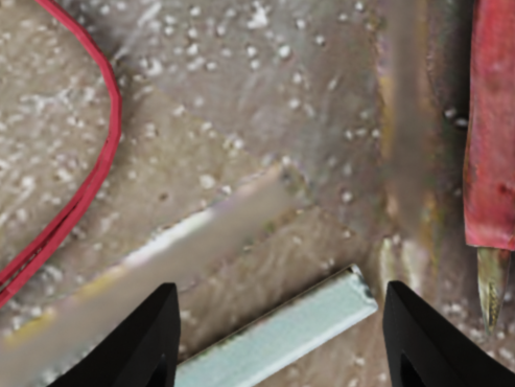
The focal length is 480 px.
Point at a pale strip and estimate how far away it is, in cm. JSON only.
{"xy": [299, 316], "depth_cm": 15.0}
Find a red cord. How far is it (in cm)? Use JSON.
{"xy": [68, 220], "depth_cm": 14.6}
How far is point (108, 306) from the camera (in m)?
0.150
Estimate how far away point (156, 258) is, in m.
0.154
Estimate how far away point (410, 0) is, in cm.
18.4
